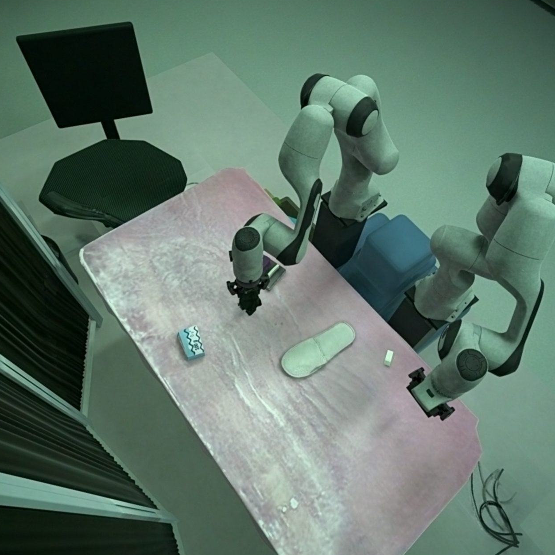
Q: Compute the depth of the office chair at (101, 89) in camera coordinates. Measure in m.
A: 2.01
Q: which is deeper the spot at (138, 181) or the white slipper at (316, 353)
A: spot at (138, 181)
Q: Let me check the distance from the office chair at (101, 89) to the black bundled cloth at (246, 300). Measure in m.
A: 1.25
